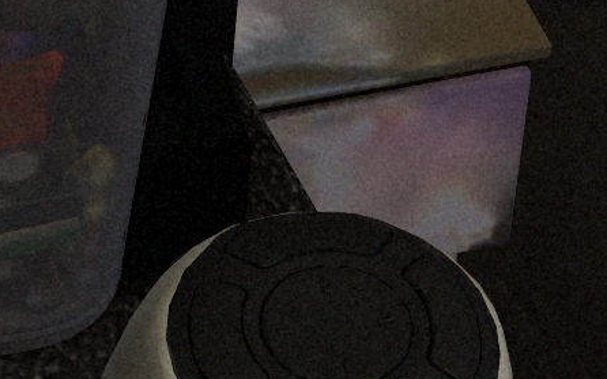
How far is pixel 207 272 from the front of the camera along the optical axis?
1.021m

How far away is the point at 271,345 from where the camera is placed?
1007 mm

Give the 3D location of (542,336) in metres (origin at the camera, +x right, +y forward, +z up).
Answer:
(0.136, 2.824, -0.083)

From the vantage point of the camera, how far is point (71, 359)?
156.4 cm

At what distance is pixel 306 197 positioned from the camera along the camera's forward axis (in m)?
1.627

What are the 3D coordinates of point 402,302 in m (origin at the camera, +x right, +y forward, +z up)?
(0.020, 1.019, -0.023)

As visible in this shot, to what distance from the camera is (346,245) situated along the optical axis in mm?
1027

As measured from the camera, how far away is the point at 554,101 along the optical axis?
2.971 metres

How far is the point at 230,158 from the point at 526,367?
125.5 cm

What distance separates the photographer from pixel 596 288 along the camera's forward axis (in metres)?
2.856

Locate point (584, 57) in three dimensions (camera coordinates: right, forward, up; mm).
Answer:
(170, 3002, 80)

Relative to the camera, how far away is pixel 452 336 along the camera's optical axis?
101.4 centimetres

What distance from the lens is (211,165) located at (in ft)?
5.127
